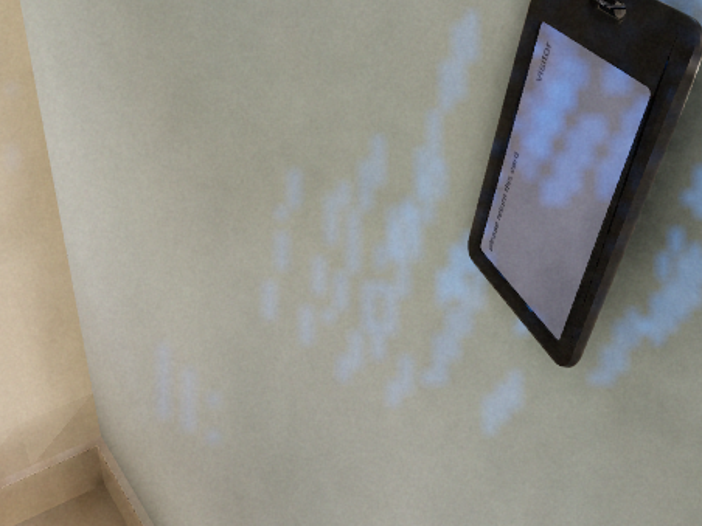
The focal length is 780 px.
Query: Give me the range from the camera to the badge holder @ (576, 67). In millimetres, please. Return JSON.
Result: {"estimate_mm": 231}
Query: Say the depth of the spot at (333, 284). In millimetres, please. Return JSON.
Result: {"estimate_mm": 415}
Query: Guess how far the spot at (109, 176) is from the lens. In millimetres, please. Return JSON.
Result: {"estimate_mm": 660}
Query: Okay, the spot at (261, 86) versus the spot at (517, 154): which one's closer to the camera? Return JSON.
Result: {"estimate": "spot at (517, 154)"}
Query: which of the spot at (462, 264) and the spot at (594, 200) does the camera see from farther away
Return JSON.
Result: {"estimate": "spot at (462, 264)"}
